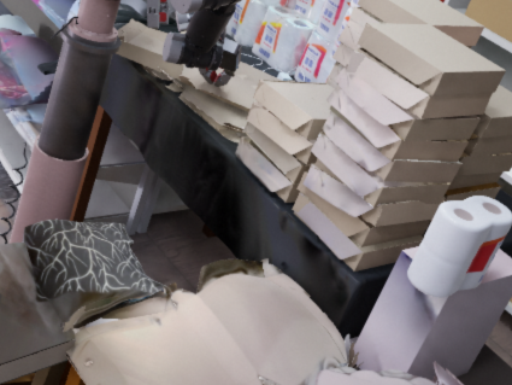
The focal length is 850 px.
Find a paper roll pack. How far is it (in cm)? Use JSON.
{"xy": [474, 248], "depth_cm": 171.4}
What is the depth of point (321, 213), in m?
2.093
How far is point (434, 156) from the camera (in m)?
1.973
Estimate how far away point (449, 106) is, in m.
1.899
